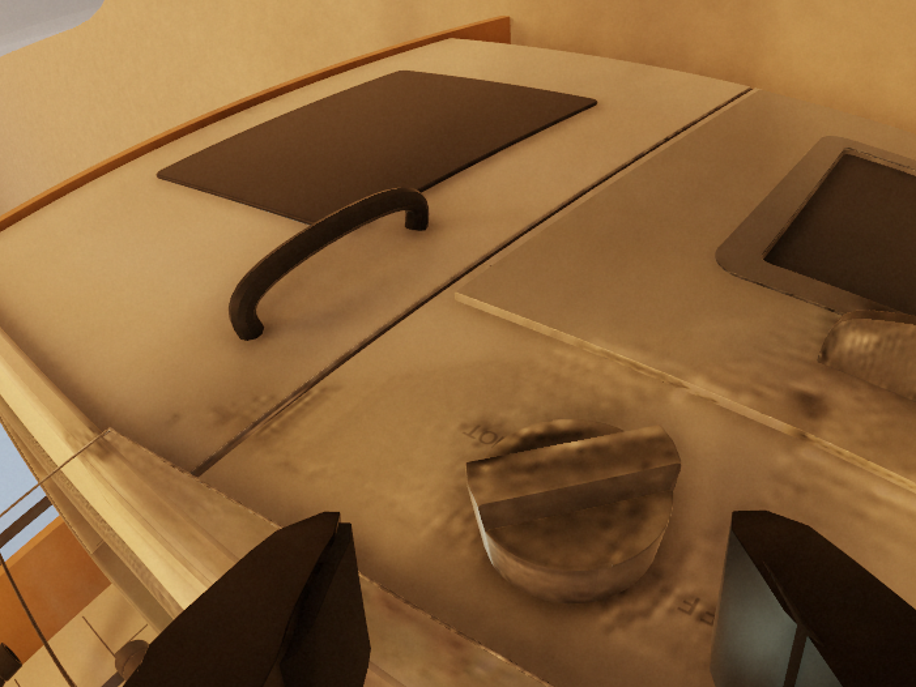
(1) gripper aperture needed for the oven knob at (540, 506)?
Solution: A grasp on the oven knob at (540, 506) requires a jaw opening of about 3.9 cm.
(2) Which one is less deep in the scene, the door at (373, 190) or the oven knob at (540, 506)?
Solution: Out of the door at (373, 190) and the oven knob at (540, 506), closest to the camera is the oven knob.
